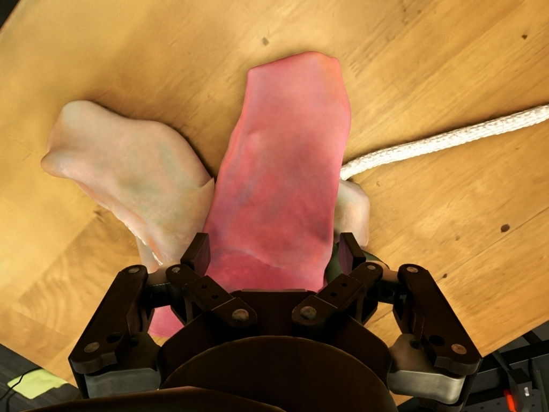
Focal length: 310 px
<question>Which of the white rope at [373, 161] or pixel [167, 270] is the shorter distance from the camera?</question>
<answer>Pixel [167, 270].</answer>
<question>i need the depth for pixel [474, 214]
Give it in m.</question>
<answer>0.315 metres.</answer>
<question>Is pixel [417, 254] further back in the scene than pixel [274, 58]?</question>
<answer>Yes.</answer>
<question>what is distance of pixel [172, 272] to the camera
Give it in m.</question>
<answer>0.155 metres.</answer>
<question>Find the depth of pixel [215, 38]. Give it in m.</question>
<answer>0.250 metres.</answer>
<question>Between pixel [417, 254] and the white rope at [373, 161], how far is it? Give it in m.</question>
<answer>0.128 metres.</answer>
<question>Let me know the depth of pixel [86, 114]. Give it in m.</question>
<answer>0.247 metres.</answer>
